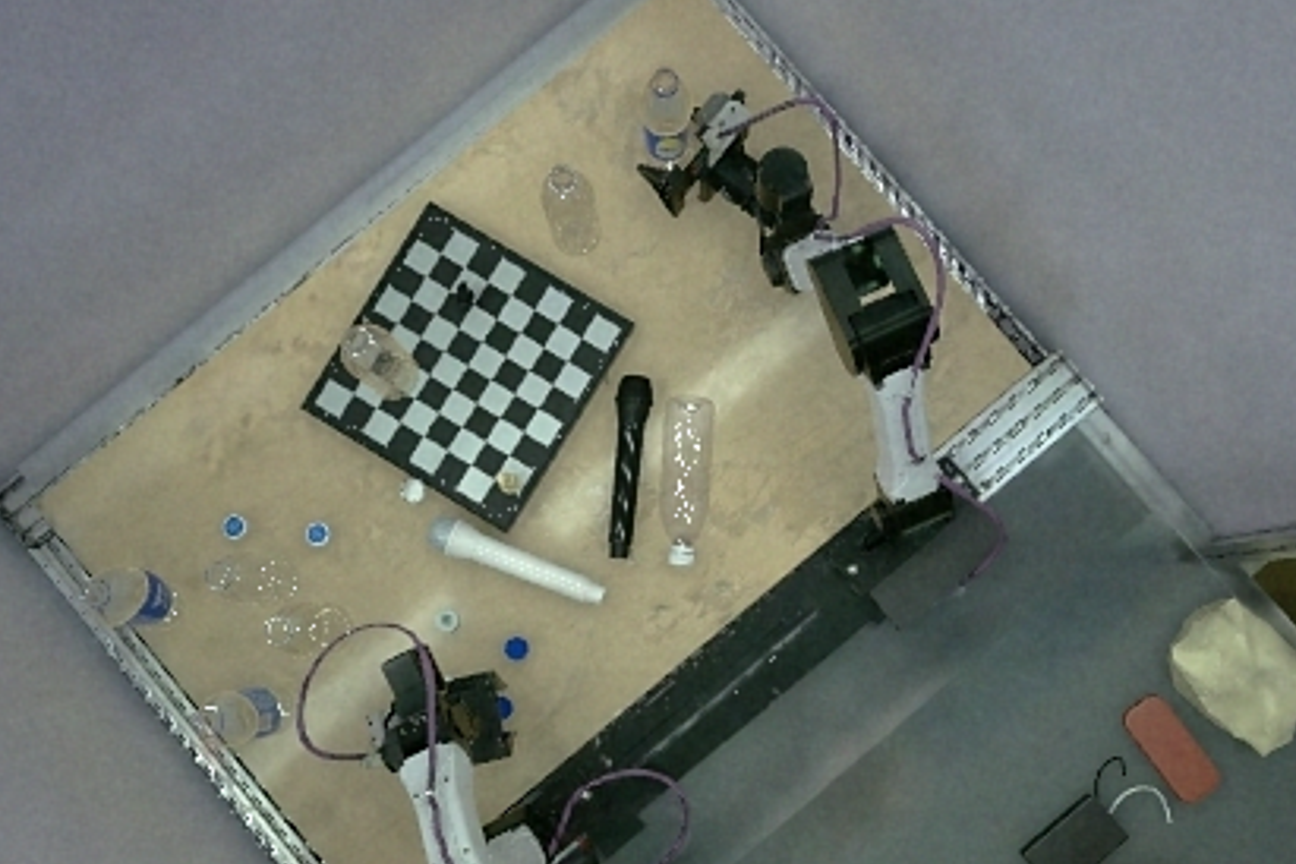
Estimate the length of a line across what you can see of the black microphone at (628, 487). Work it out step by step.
True size ≈ 22.8 cm
Endpoints: (625, 557), (635, 375)
Apparent size = sqrt((635 - 625)^2 + (557 - 375)^2) = 182 px
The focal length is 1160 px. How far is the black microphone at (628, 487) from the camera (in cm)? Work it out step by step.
Distance from the camera = focal length * true size / apparent size = 1160 * 22.8 / 182 = 145.3 cm
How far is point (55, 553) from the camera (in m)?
1.534
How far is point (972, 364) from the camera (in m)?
1.498
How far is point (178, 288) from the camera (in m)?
1.429
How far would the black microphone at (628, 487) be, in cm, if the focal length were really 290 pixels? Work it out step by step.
Distance from the camera = focal length * true size / apparent size = 290 * 22.8 / 182 = 36.3 cm
